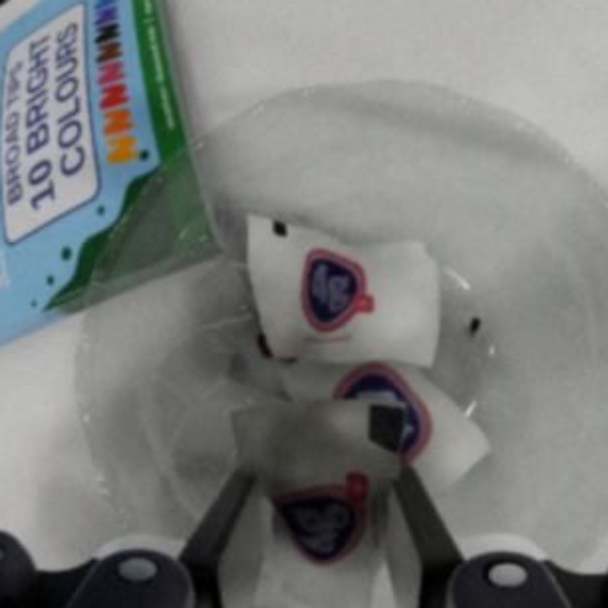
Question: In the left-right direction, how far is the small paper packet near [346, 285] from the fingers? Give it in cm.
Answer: 0.6 cm to the right

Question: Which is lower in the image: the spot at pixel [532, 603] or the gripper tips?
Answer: the spot at pixel [532, 603]

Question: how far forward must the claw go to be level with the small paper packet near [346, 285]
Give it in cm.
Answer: 2.6 cm

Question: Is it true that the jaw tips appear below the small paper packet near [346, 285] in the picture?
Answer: yes

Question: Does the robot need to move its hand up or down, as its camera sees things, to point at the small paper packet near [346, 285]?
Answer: up

